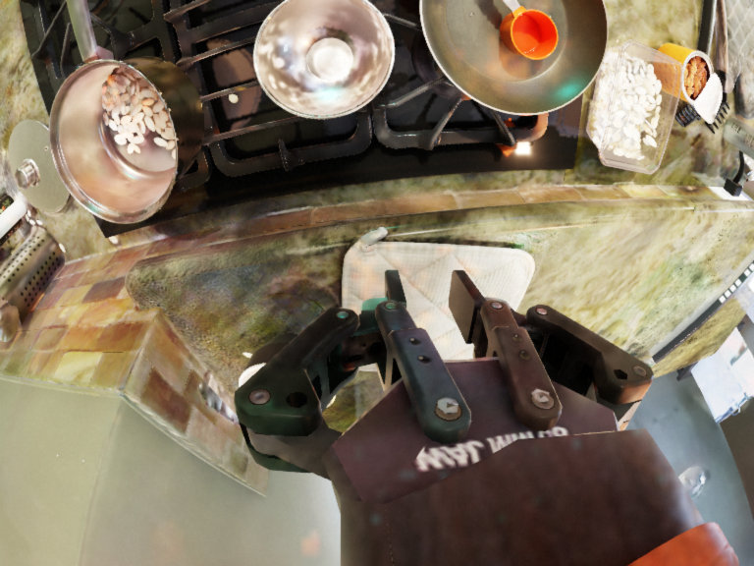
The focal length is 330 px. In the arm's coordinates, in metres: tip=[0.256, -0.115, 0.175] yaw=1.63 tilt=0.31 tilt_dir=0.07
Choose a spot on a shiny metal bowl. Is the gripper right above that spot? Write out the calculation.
Shiny metal bowl: at (330, 58)
Spot straight below the gripper: (389, 133)
Error right in the image ≈ -0.068 m
Error up in the image ≈ 0.093 m
Image right, in the arm's axes = (cos(yaw), sin(yaw)) = (cos(1.63), sin(1.63)) = (-0.059, 0.998)
Image up, in the arm's axes = (-sin(yaw), cos(yaw)) = (-0.998, -0.059)
Move = error right × image right + error up × image up = -0.068 × (-0.059, 0.998) + 0.093 × (-0.998, -0.059) = (-0.089, -0.073) m
Target = tip + move = (0.256, -0.115) + (-0.089, -0.073) = (0.167, -0.188) m
Length of the move = √((-0.089)² + (-0.073)²) = 0.115 m
Lined up (within 0.02 m)? 0.115 ≥ 0.02, so no
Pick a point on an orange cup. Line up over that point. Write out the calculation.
Orange cup: at (535, 44)
Spot straight below the gripper: (389, 133)
Error right in the image ≈ 0.147 m
Error up in the image ≈ 0.135 m
Image right, in the arm's axes = (cos(yaw), sin(yaw)) = (cos(1.63), sin(1.63)) = (-0.059, 0.998)
Image up, in the arm's axes = (-sin(yaw), cos(yaw)) = (-0.998, -0.059)
Move = error right × image right + error up × image up = 0.147 × (-0.059, 0.998) + 0.135 × (-0.998, -0.059) = (-0.143, 0.139) m
Target = tip + move = (0.256, -0.115) + (-0.143, 0.139) = (0.113, 0.024) m
Length of the move = √((-0.143)² + 0.139²) = 0.199 m
Already lined up (within 0.02 m)? 0.199 ≥ 0.02, so no
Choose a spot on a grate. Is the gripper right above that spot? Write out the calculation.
Grate: at (187, 63)
Spot straight below the gripper: (389, 133)
Error right in the image ≈ -0.228 m
Error up in the image ≈ 0.107 m
Image right, in the arm's axes = (cos(yaw), sin(yaw)) = (cos(1.63), sin(1.63)) = (-0.059, 0.998)
Image up, in the arm's axes = (-sin(yaw), cos(yaw)) = (-0.998, -0.059)
Move = error right × image right + error up × image up = -0.228 × (-0.059, 0.998) + 0.107 × (-0.998, -0.059) = (-0.093, -0.234) m
Target = tip + move = (0.256, -0.115) + (-0.093, -0.234) = (0.163, -0.349) m
Length of the move = √((-0.093)² + (-0.234)²) = 0.252 m
Lined up (within 0.02 m)? 0.252 ≥ 0.02, so no
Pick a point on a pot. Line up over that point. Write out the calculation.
Pot: at (87, 156)
Spot straight below the gripper: (389, 133)
Error right in the image ≈ -0.371 m
Error up in the image ≈ 0.030 m (measured in the arm's xy plane; from this camera angle, the point appears below the landing spot)
Image right, in the arm's axes = (cos(yaw), sin(yaw)) = (cos(1.63), sin(1.63)) = (-0.059, 0.998)
Image up, in the arm's axes = (-sin(yaw), cos(yaw)) = (-0.998, -0.059)
Move = error right × image right + error up × image up = -0.371 × (-0.059, 0.998) + 0.030 × (-0.998, -0.059) = (-0.008, -0.372) m
Target = tip + move = (0.256, -0.115) + (-0.008, -0.372) = (0.248, -0.487) m
Length of the move = √((-0.008)² + (-0.372)²) = 0.372 m
Already lined up (within 0.02 m)? 0.372 ≥ 0.02, so no
